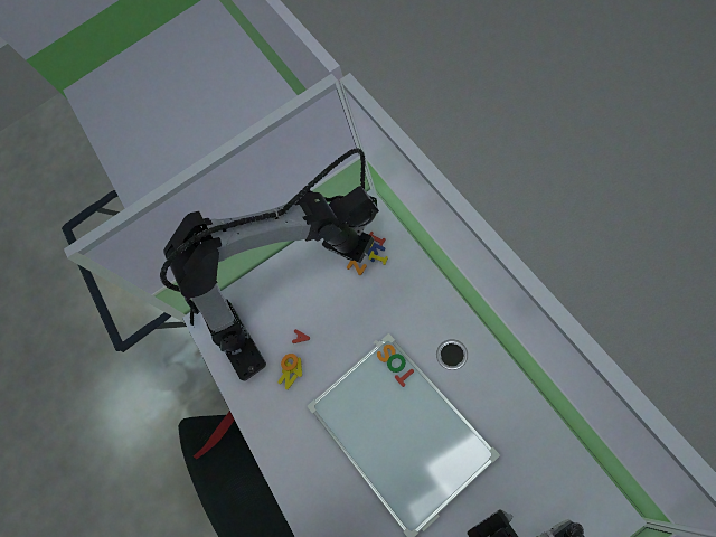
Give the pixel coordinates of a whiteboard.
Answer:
(395, 446)

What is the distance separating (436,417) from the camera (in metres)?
1.121

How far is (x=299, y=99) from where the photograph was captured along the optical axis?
3.293 ft

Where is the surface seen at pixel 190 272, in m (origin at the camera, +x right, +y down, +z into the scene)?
(-0.278, 0.007, 0.876)

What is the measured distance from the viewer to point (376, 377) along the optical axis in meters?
1.177

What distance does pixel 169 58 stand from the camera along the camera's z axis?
5.512ft

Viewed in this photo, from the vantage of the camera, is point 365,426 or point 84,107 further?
point 84,107

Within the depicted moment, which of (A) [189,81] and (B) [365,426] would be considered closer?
(B) [365,426]

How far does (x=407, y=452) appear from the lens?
1.107m

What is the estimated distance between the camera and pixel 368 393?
1.168m

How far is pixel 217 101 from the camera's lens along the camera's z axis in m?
1.575

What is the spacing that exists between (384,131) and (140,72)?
1.117 metres

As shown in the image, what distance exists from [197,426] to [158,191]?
542 mm

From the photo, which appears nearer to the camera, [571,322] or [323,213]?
[571,322]

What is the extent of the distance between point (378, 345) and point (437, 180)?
0.461 metres

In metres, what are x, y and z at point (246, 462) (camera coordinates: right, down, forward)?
(-0.269, 0.468, 1.270)

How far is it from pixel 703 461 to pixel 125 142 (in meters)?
1.588

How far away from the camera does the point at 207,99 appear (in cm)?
158.6
